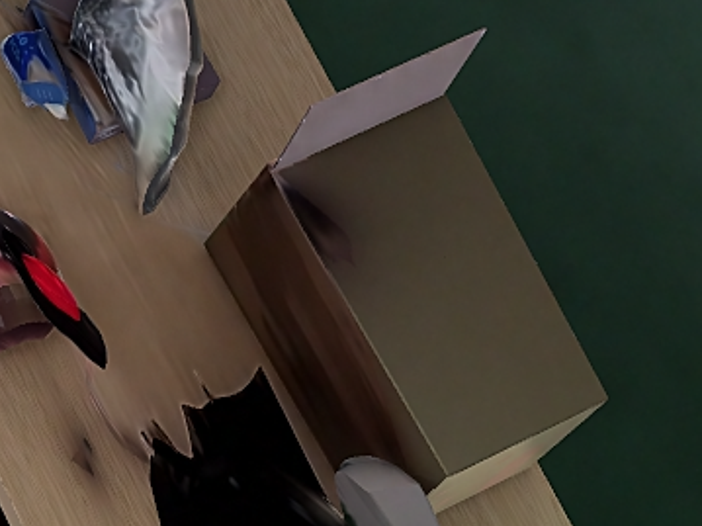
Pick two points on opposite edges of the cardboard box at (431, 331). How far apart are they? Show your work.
Physical size: about 46.4 cm
Endpoints: (327, 98), (498, 482)
Size in pixels = sqrt((498 - 327)^2 + (482 - 98)^2) = 420 px
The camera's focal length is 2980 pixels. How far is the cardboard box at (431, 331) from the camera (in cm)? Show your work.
Depth = focal length * physical size / size in pixels = 2980 * 46.4 / 420 = 329.2 cm
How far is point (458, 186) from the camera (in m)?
3.28
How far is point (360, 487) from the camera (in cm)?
312.6
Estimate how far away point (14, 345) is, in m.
3.24
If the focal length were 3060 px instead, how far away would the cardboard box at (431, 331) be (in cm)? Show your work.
Depth = focal length * physical size / size in pixels = 3060 * 46.4 / 420 = 338.1 cm
